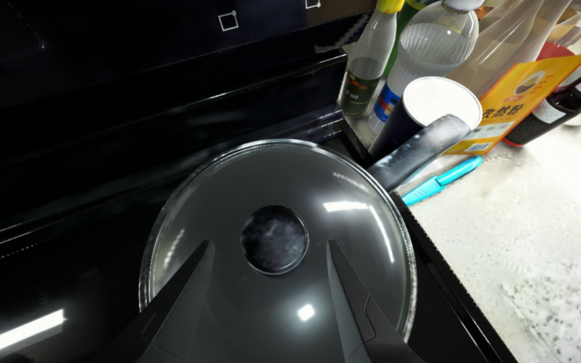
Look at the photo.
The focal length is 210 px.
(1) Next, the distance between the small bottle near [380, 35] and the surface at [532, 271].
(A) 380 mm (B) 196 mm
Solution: A
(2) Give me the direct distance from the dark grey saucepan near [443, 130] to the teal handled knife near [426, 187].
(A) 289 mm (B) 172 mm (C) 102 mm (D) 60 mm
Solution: B
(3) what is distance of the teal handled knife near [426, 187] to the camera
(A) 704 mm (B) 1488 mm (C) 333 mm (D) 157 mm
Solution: C
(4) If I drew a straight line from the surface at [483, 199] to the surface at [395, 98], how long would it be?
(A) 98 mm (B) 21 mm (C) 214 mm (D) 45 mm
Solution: C
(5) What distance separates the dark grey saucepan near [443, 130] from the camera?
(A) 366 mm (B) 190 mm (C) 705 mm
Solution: B
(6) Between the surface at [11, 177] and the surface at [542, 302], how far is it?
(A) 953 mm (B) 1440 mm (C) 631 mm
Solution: C
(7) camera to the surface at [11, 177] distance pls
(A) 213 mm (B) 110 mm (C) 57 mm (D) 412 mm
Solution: A
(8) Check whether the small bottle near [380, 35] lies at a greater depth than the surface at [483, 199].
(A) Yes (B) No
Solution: B
